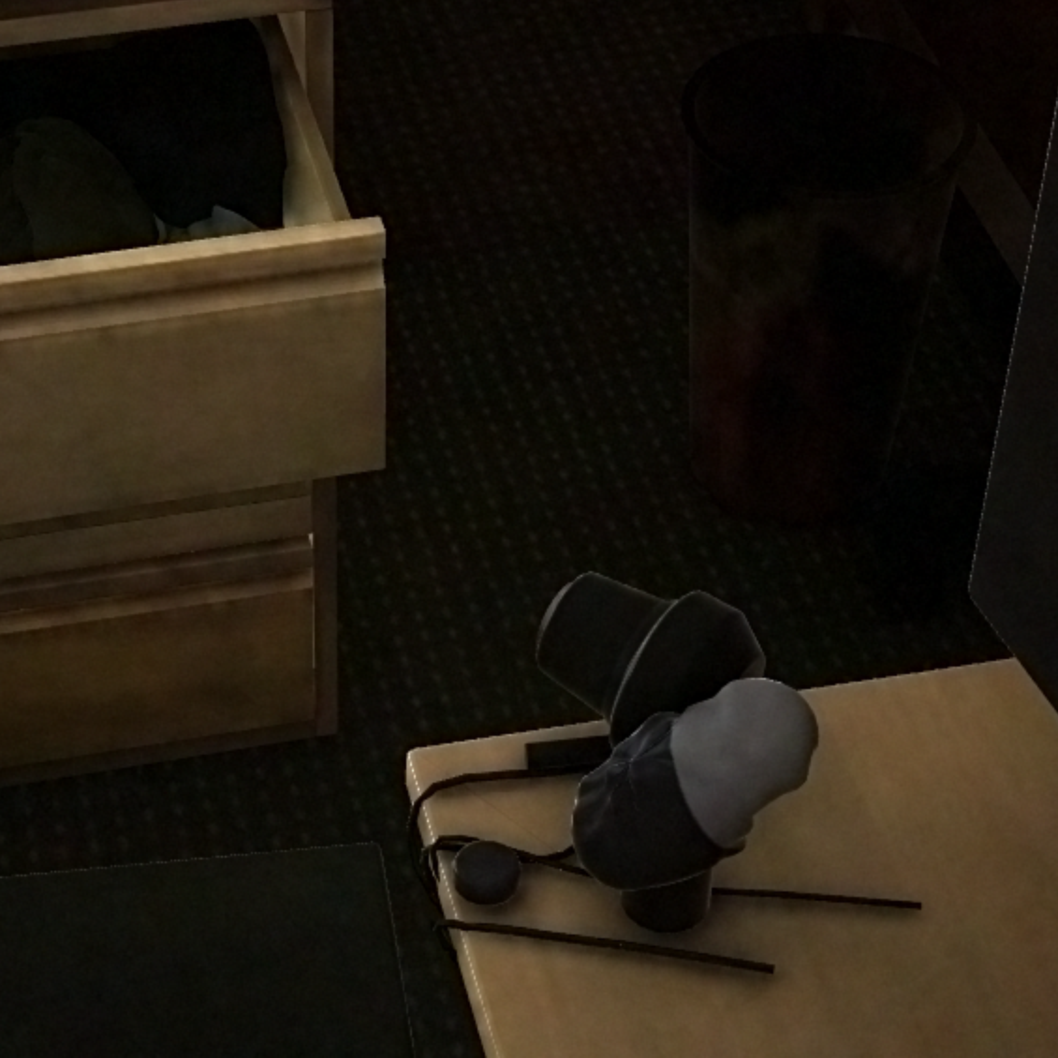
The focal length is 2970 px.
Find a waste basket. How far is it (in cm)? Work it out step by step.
Position in the image: (841, 281)
Edges: (724, 503), (850, 35)
Size in pixels = √((850 - 724)² + (503 - 35)²) = 485 px
Real size ≈ 45.1 cm
Depth = focal length · real size / size in pixels = 2970 · 45.1 / 485 = 276.2 cm
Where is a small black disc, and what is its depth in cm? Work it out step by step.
Position in the image: (487, 877)
Edges: (453, 873), (520, 873)
Size in pixels = 520 - 453 = 67 px
Real size ≈ 3.3 cm
Depth = focal length · real size / size in pixels = 2970 · 3.3 / 67 = 146.3 cm
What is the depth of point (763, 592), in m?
2.733
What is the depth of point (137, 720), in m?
2.520
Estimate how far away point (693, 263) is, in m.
2.689
